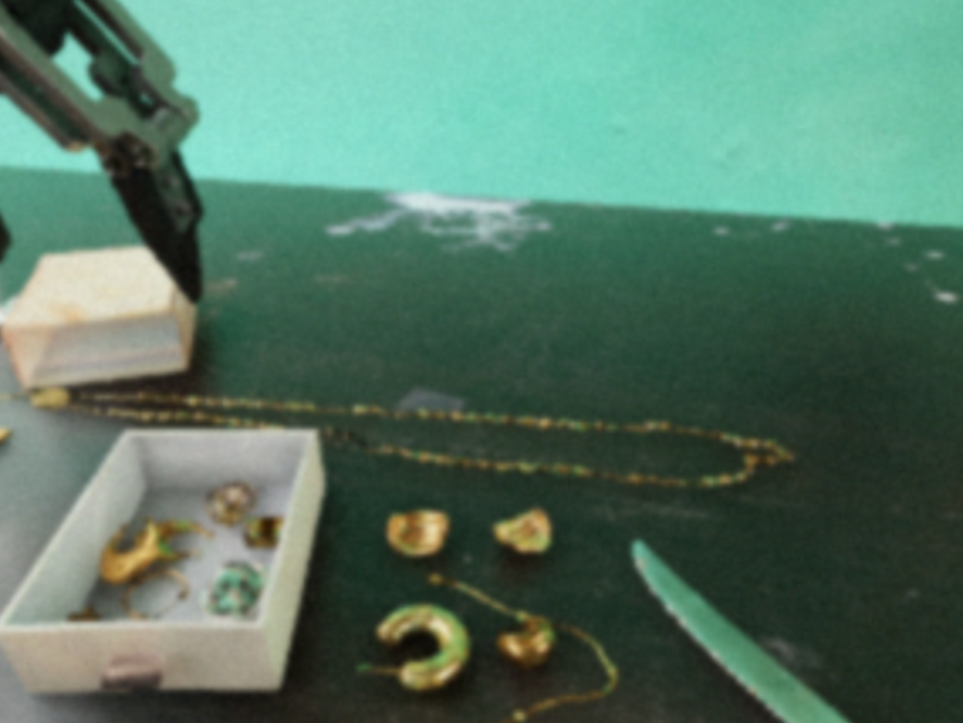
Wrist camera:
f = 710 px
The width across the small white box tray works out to 70 mm.
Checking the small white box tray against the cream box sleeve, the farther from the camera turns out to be the cream box sleeve.
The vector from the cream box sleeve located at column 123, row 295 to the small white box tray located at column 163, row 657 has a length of 199 mm.
